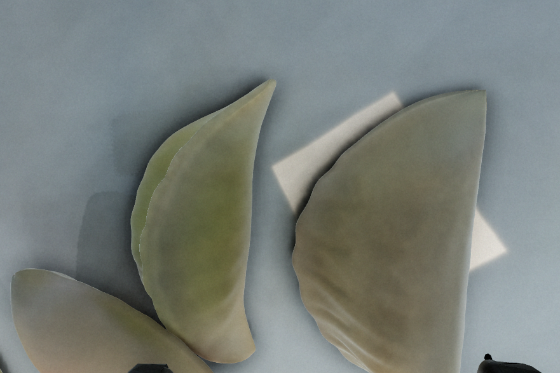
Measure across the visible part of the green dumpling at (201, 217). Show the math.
Real size ≈ 2.0 cm
Edges: (132, 212), (251, 221)
Apparent size = √((251 − 132)² + (221 − 212)²) = 119 px
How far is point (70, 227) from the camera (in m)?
0.122
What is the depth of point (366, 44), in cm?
10.8
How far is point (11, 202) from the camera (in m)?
0.121
